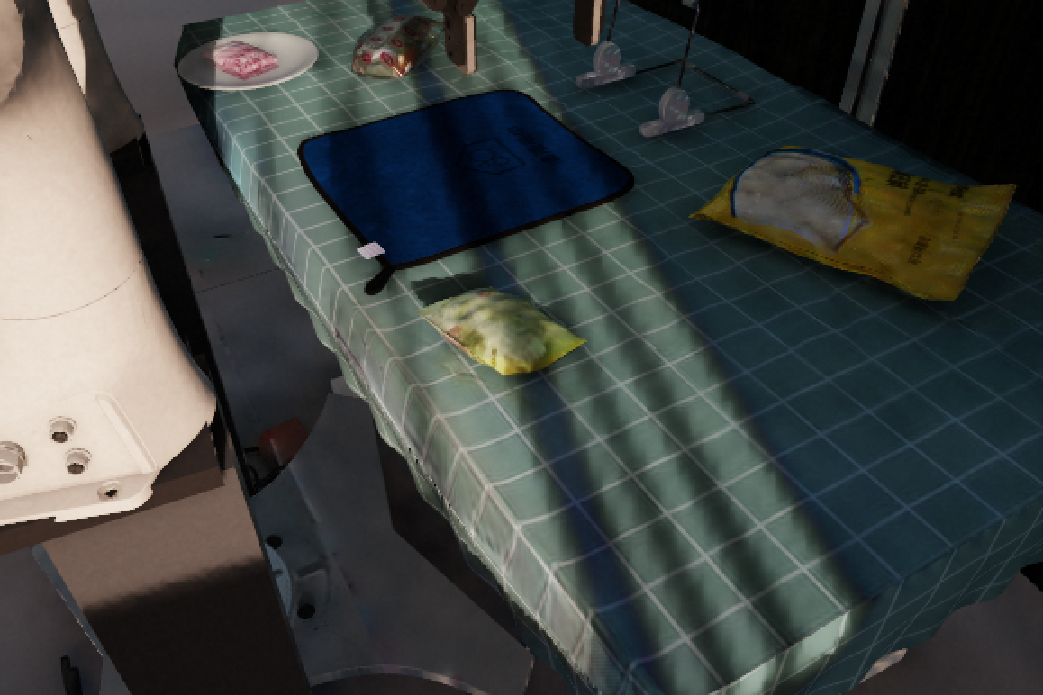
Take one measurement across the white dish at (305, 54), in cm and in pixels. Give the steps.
True size ≈ 18.4 cm
Edge pixels: (180, 61), (314, 61)
Apparent size = 314 - 180 = 134 px
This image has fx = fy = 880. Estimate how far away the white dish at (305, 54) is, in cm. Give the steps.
Distance from the camera = focal length × true size / apparent size = 880 × 18.4 / 134 = 120.8 cm
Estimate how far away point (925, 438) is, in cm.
63.7
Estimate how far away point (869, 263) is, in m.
0.762
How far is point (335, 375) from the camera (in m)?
1.714
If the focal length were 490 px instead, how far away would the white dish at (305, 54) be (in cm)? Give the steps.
Distance from the camera = focal length × true size / apparent size = 490 × 18.4 / 134 = 67.3 cm
